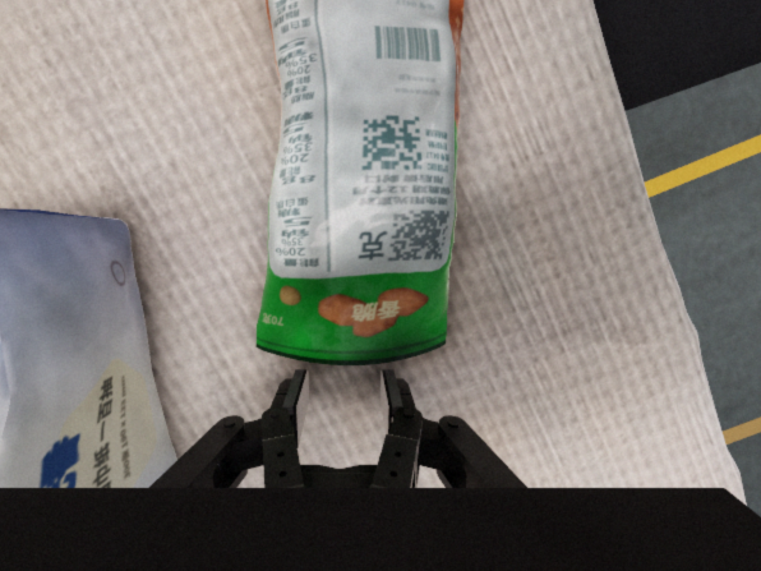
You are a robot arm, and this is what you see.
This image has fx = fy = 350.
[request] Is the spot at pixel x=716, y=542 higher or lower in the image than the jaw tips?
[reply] In the image, the spot at pixel x=716, y=542 appears lower than the jaw tips.
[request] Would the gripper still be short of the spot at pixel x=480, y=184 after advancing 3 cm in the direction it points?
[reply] No.
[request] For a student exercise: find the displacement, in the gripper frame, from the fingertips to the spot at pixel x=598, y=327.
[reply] Shift 14.8 cm to the right, 3.0 cm up and 1.6 cm forward.
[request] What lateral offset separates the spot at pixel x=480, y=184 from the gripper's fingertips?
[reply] About 7.4 cm to the right.
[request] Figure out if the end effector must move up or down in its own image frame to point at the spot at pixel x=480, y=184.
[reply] Up.
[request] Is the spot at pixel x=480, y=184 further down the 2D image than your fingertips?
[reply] No.
